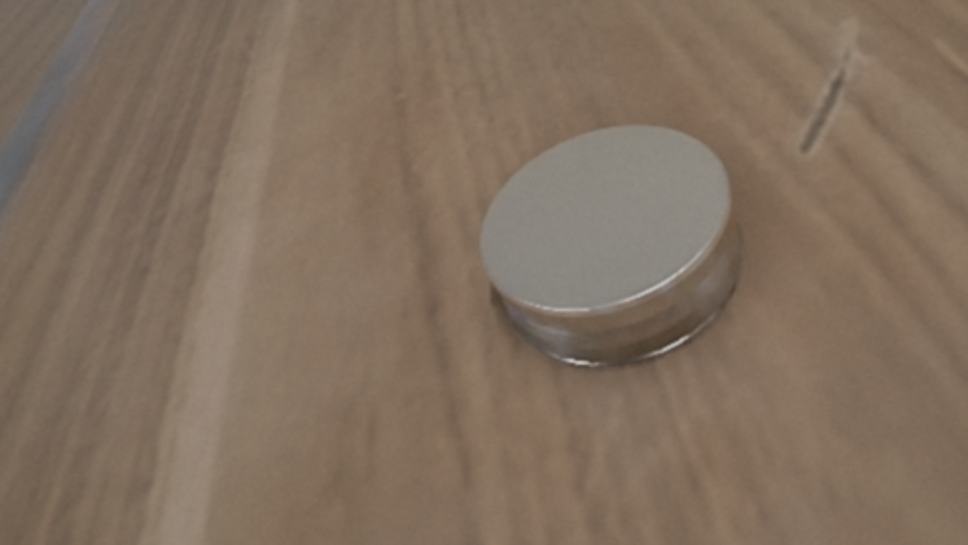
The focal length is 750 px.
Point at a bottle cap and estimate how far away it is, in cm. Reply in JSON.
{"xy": [595, 238], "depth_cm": 10.5}
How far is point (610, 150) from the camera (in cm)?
11.7
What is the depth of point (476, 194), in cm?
14.2
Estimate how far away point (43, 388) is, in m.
0.142
